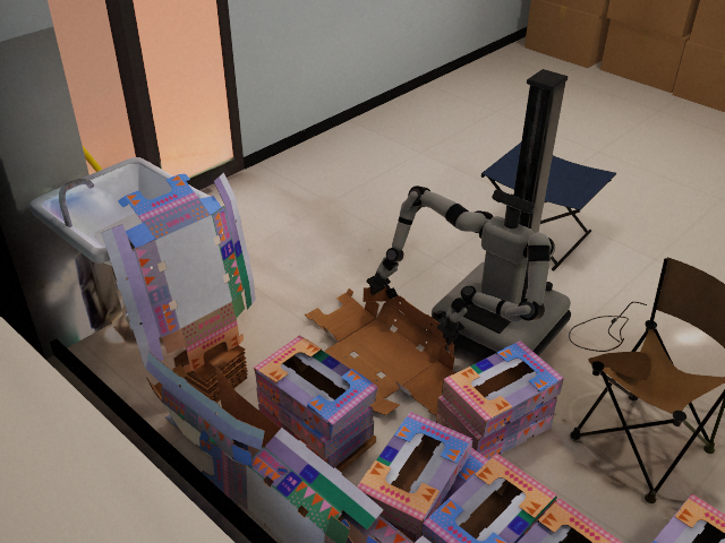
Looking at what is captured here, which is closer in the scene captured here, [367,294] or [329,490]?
[329,490]

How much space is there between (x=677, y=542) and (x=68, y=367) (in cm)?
250.6

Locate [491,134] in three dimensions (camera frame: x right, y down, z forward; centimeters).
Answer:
(84.4, -90.3, 515.8)

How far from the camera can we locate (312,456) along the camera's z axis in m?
2.693

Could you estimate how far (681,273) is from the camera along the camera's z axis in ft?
9.389

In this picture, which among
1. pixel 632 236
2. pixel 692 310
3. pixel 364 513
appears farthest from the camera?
pixel 632 236

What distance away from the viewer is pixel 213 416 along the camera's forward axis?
274.8cm

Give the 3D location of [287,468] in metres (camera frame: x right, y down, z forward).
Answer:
(-0.258, 0.676, 2.688)

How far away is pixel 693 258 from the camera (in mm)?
4097

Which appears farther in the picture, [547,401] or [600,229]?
[600,229]

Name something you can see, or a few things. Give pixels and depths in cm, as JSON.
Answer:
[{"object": "cardboard box", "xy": [479, 398], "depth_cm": 292.9}, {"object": "large colourful cardboard", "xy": [188, 233], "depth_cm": 295.9}, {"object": "fruit box", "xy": [483, 445], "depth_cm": 294.1}, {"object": "folding camp chair", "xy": [664, 387], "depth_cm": 296.3}]

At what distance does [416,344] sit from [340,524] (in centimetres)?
122.7

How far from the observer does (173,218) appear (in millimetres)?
2940

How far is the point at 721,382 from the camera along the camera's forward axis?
285.7 centimetres

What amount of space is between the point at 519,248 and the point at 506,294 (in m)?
0.281

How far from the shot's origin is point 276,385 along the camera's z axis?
2.935 metres

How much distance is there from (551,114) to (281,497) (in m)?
1.705

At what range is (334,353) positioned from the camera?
351.6 centimetres
